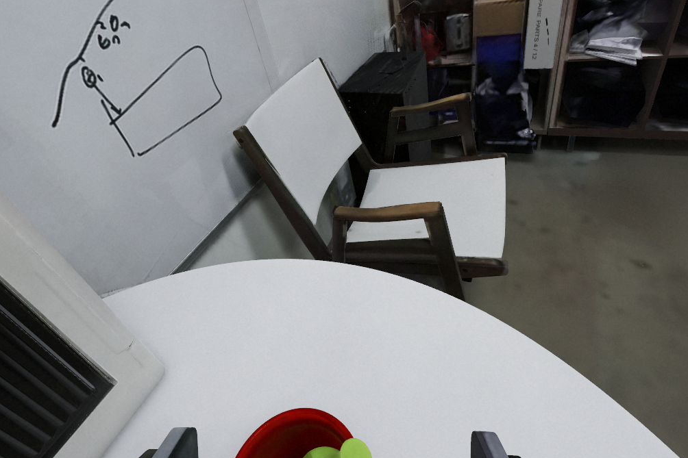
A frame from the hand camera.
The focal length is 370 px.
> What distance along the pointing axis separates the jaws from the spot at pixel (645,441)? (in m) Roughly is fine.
0.15 m
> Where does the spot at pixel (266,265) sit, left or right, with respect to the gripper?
left
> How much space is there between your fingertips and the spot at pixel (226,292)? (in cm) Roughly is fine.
39 cm
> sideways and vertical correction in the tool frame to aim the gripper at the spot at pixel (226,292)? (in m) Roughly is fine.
0.16 m to the left and 0.09 m down
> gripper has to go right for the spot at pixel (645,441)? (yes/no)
yes
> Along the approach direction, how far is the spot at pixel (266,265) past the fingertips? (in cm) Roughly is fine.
38 cm
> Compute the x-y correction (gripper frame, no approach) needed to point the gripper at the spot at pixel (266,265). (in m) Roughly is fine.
0.11 m to the left and 0.07 m down
